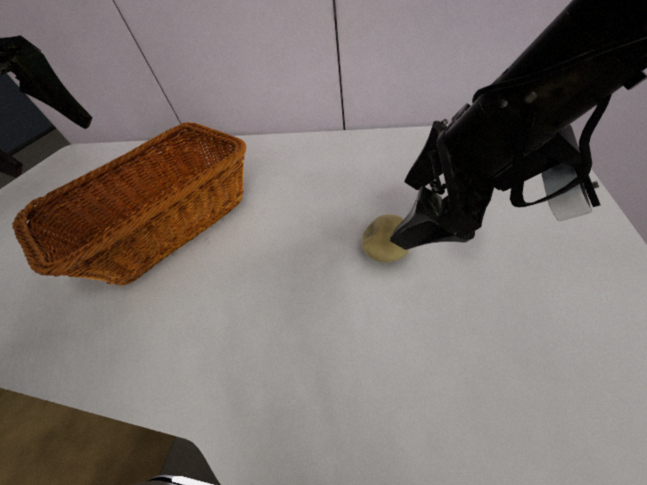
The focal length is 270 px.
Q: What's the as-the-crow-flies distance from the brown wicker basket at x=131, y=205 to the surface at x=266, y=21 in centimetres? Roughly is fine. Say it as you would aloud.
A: thirty-nine centimetres
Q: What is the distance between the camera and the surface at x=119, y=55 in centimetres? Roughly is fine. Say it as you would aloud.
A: fifty-seven centimetres
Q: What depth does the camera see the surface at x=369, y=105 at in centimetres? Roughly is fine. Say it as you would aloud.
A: fifty-five centimetres
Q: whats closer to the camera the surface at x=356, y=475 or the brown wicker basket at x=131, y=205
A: the surface at x=356, y=475
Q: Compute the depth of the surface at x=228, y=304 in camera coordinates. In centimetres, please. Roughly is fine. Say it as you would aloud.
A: thirty-three centimetres
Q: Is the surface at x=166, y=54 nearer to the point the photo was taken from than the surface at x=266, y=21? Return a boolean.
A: false
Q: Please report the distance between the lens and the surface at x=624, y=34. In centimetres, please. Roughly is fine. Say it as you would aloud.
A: fourteen centimetres
